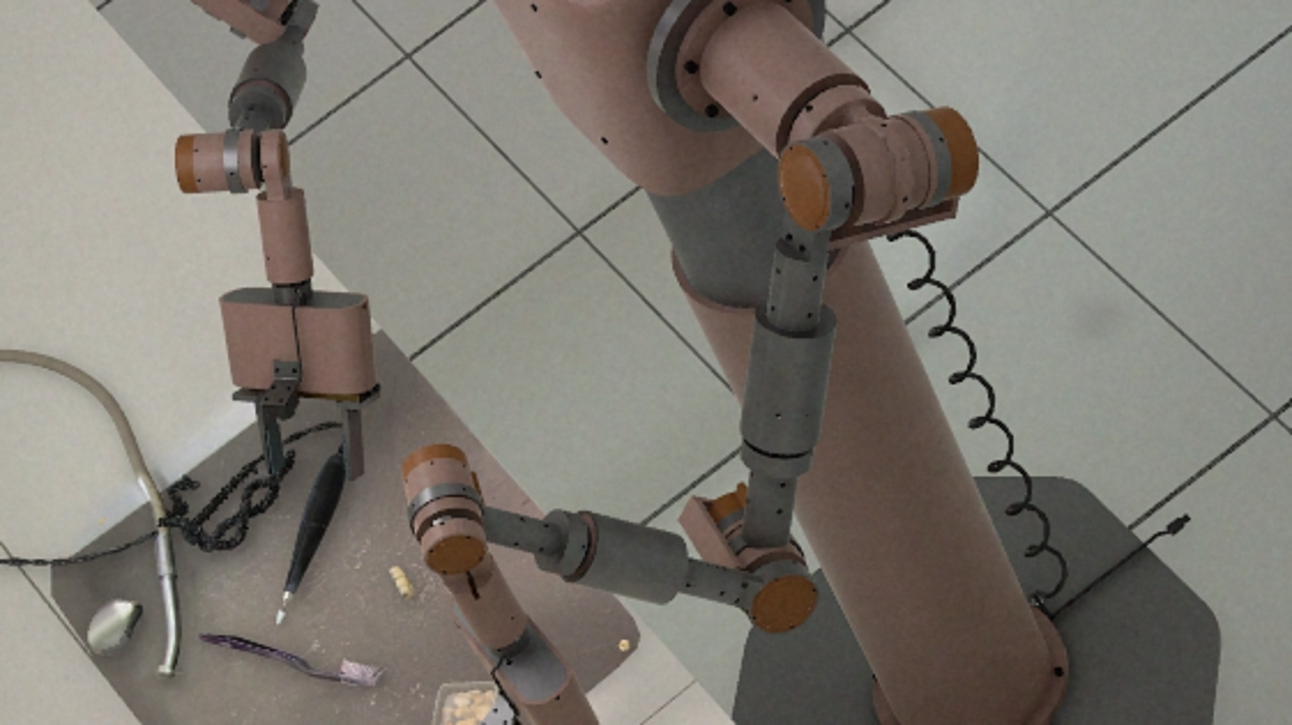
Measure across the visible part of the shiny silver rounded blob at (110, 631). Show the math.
True size ≈ 5.4 cm
Opposite edges: (101, 653), (124, 600)
Apparent size = √((124 - 101)² + (653 - 600)²) = 58 px
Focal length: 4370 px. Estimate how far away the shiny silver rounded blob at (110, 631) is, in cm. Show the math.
Distance = focal length × true size / apparent size = 4370 × 5.4 / 58 = 406.9 cm
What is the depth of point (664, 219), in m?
3.946
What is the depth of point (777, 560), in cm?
359.1
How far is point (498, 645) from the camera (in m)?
3.473
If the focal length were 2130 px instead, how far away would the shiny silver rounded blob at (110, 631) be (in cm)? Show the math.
Distance = focal length × true size / apparent size = 2130 × 5.4 / 58 = 198.3 cm
